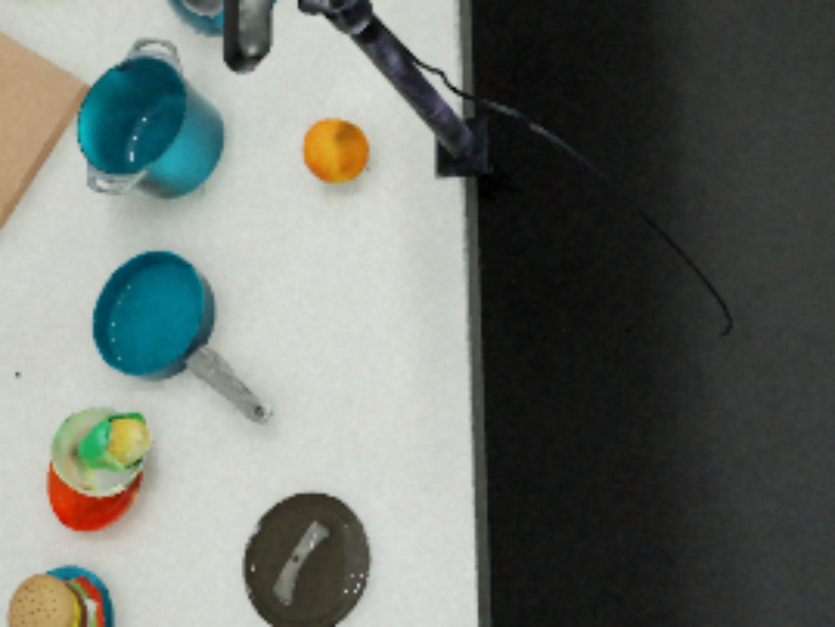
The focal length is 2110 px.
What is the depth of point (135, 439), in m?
1.755
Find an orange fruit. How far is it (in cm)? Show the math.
Position in the image: (321, 144)
Opposite edges: (301, 150), (368, 150)
Apparent size = 368 − 301 = 67 px
Physical size ≈ 5.8 cm
Distance from the camera = focal length × physical size ÷ apparent size = 2110 × 5.8 ÷ 67 = 182.7 cm
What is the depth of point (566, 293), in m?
2.521
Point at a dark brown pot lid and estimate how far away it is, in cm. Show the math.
Position in the image: (318, 535)
Opposite edges: (275, 626), (338, 500)
Apparent size = √((338 − 275)² + (626 − 500)²) = 141 px
Physical size ≈ 11.1 cm
Distance from the camera = focal length × physical size ÷ apparent size = 2110 × 11.1 ÷ 141 = 166.1 cm
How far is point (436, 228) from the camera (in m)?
1.767
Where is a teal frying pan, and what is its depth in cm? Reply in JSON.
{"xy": [172, 330], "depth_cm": 185.2}
